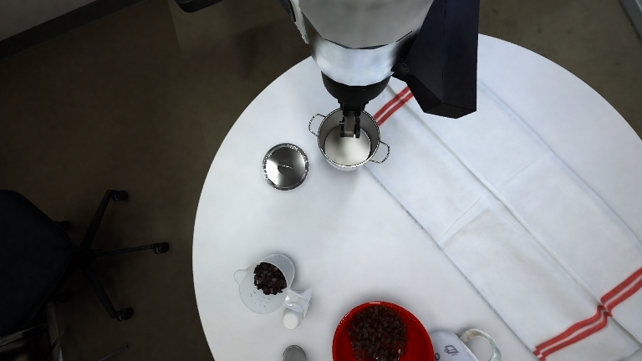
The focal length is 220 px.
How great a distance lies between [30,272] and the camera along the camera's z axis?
78.3 centimetres

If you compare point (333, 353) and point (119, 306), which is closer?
point (333, 353)

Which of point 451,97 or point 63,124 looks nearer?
point 451,97

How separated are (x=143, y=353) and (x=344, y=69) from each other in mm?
1765

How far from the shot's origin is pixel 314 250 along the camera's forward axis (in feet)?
1.427

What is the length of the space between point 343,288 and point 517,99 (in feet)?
1.647

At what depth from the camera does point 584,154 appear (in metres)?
0.406

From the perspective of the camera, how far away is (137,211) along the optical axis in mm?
1277

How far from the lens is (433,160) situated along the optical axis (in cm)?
42.2

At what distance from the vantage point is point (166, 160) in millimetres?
1289

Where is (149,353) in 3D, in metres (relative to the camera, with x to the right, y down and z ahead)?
(-0.939, 0.948, 1.190)

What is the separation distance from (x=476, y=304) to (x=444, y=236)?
0.133 metres

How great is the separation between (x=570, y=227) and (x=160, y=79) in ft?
6.120

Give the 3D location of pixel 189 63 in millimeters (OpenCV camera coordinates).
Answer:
(-808, -721, 1336)

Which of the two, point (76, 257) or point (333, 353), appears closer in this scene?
point (333, 353)

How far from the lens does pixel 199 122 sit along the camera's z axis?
1.291m

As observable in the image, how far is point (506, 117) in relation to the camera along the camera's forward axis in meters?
0.417
